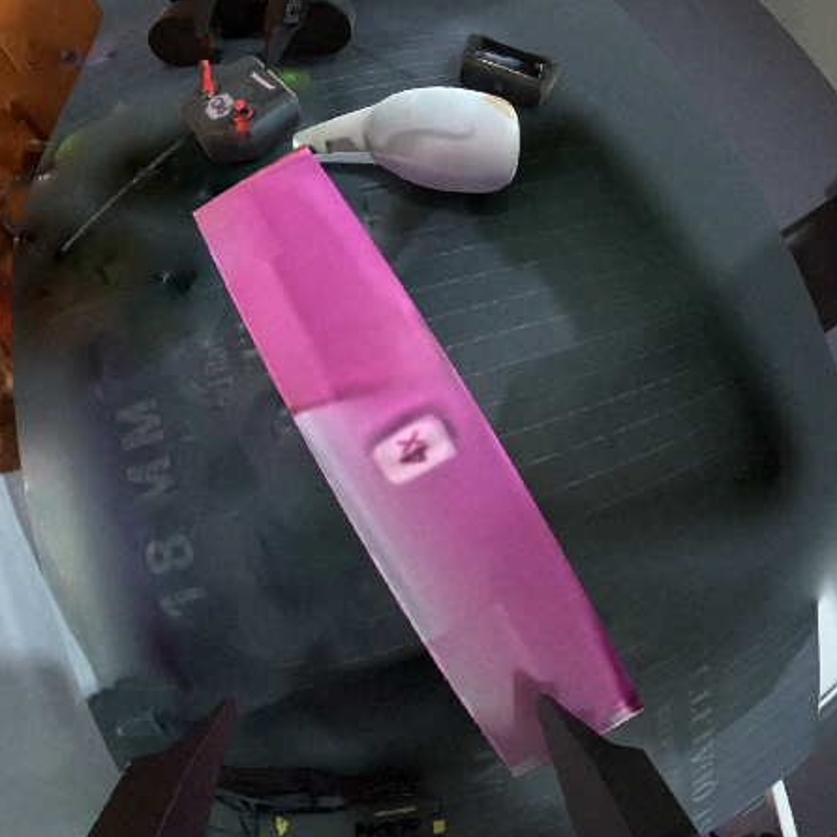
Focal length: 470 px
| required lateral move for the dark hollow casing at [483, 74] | right |
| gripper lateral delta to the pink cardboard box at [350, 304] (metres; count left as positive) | 0.011 |
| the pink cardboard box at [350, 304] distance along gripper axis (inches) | 2.2 |
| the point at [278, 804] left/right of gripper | left |
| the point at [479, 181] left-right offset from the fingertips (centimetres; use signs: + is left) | -6.1 |
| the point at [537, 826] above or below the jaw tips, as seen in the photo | below |
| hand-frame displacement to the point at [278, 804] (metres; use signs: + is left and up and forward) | (0.055, -0.150, 0.065) |
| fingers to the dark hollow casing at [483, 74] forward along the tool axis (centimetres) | 21.7 |
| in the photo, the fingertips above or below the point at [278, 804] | above |
